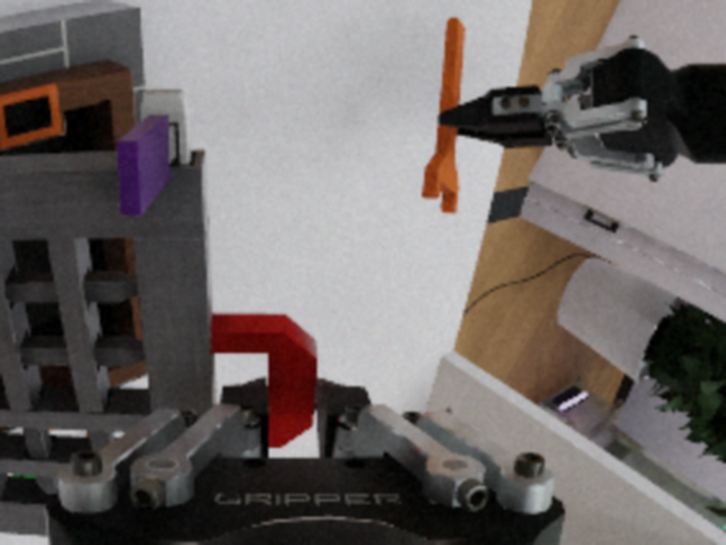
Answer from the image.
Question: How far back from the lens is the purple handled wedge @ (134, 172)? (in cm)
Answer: 14.5

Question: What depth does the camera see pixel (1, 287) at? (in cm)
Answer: 18.5

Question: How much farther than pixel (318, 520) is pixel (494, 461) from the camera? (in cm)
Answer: 3.7

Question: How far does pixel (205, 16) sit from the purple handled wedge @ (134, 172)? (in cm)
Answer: 23.0

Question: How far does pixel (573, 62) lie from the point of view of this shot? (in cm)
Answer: 32.9

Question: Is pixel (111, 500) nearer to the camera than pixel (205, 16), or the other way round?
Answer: pixel (111, 500)

